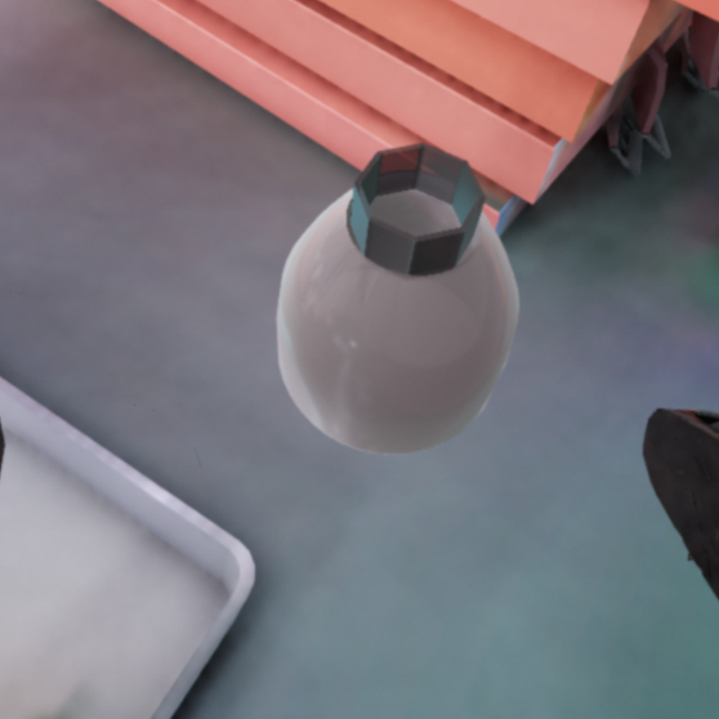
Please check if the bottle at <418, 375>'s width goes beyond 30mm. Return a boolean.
True
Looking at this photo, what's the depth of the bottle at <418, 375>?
183mm.
